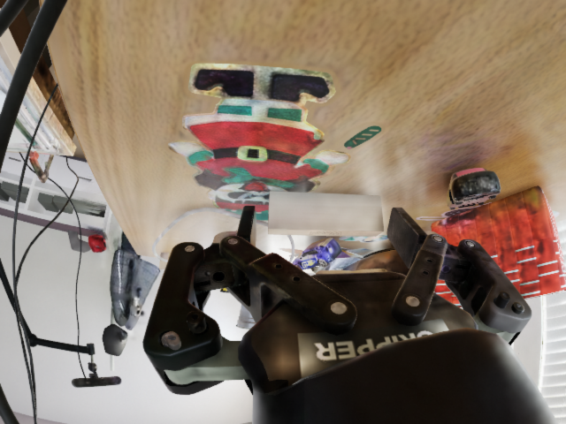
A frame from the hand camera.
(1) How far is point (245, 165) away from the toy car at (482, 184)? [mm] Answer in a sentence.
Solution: A straight line from point (245, 165) to the toy car at (482, 184) would be 123 millimeters long.
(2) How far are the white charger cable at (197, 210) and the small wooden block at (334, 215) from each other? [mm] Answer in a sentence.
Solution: Measured point to point, the white charger cable at (197, 210) and the small wooden block at (334, 215) are 107 millimeters apart.
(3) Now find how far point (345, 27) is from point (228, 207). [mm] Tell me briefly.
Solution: Going straight from point (228, 207) to point (345, 27) covers 162 millimeters.
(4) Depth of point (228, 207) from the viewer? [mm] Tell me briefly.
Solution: The range from the camera to point (228, 207) is 204 millimeters.
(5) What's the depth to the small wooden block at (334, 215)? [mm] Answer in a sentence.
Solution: The small wooden block at (334, 215) lies at roughly 168 millimeters from the camera.
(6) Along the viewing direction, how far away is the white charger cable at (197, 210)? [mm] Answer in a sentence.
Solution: The white charger cable at (197, 210) lies at roughly 204 millimeters from the camera.
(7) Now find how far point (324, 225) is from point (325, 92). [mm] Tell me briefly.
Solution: Between point (325, 92) and point (324, 225), the distance is 94 millimeters.
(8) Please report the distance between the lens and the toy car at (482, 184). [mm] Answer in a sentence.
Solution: Measured from the camera, the toy car at (482, 184) is 103 millimeters away.
